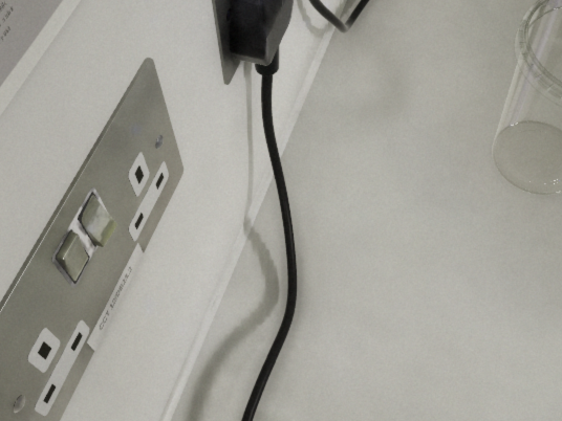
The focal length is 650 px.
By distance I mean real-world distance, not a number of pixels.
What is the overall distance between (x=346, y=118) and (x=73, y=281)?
0.346 metres

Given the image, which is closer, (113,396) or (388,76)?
(113,396)

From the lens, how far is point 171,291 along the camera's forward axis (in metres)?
0.375

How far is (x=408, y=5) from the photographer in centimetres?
61.3

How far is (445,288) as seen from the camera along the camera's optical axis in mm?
474

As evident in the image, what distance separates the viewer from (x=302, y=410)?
43.4cm

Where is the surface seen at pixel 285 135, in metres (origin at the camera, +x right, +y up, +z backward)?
(0.004, 0.062, -0.541)

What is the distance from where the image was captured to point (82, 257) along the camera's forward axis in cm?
24.8

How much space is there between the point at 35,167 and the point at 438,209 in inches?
14.21

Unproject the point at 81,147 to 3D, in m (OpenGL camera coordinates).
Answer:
(-0.070, 0.022, -0.229)

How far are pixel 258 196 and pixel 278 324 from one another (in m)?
0.106

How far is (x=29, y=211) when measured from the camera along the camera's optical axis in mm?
210

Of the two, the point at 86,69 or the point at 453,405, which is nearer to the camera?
the point at 86,69

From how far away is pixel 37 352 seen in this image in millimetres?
237

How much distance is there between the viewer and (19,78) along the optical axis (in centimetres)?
18.4

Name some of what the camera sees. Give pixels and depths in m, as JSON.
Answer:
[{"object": "double wall socket", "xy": [26, 384], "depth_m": 0.237}]

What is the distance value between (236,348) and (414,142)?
22.3cm

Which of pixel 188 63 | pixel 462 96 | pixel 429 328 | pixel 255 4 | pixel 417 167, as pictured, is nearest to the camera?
pixel 188 63
